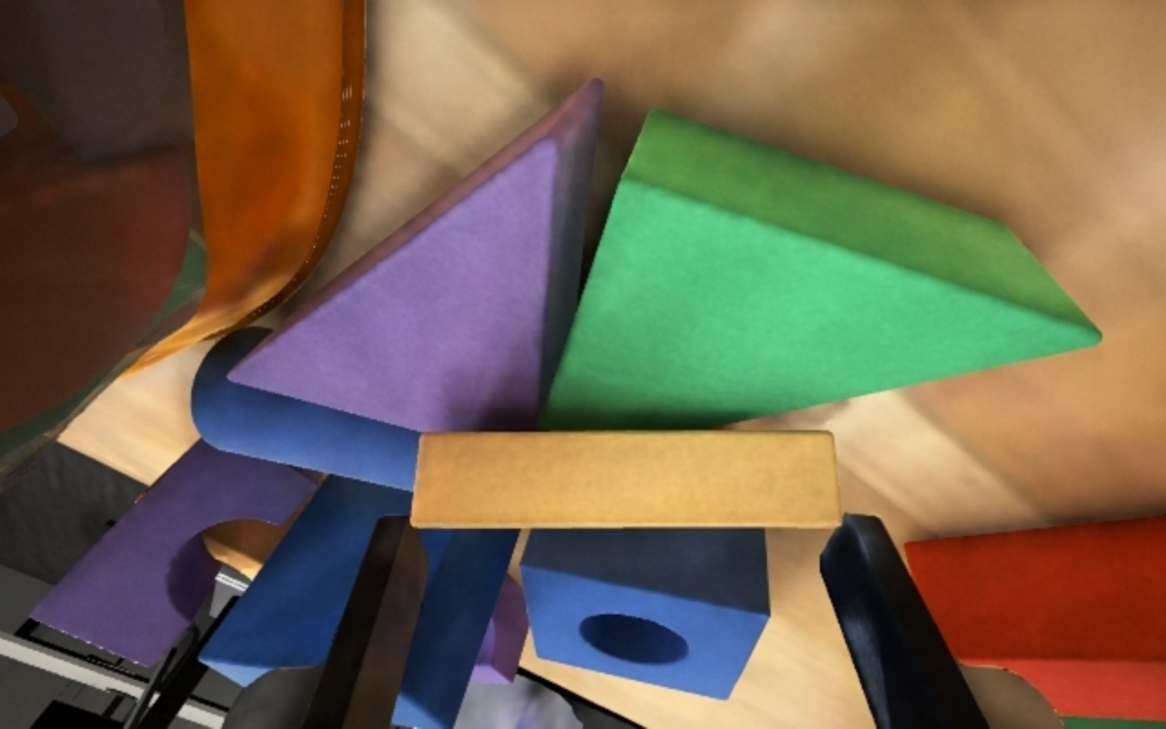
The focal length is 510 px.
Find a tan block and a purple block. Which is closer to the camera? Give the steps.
Tan block: at (562, 472), depth ≈ 8.9 cm
Purple block: at (137, 616), depth ≈ 16.1 cm
Compare the depths: 8.9 < 16.1
Closer: tan block
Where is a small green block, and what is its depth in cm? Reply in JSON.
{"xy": [818, 259], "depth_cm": 7.5}
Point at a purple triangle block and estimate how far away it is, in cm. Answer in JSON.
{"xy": [425, 332], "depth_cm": 10.1}
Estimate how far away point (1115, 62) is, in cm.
8.2
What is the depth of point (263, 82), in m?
0.09
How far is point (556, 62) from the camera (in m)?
0.10
